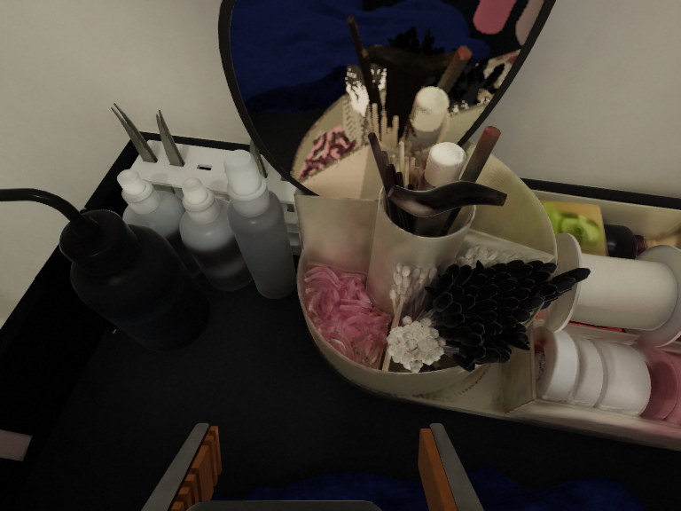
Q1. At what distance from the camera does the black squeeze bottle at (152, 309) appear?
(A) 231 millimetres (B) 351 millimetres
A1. (A)

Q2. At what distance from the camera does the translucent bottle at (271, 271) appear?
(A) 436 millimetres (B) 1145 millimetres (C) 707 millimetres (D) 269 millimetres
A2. (D)

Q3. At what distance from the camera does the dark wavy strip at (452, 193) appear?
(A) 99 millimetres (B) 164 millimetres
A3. (B)

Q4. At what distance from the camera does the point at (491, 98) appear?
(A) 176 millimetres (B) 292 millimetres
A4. (A)

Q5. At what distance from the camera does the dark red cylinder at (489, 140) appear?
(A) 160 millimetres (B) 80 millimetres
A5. (A)

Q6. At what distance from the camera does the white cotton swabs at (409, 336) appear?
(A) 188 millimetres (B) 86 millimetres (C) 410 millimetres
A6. (A)

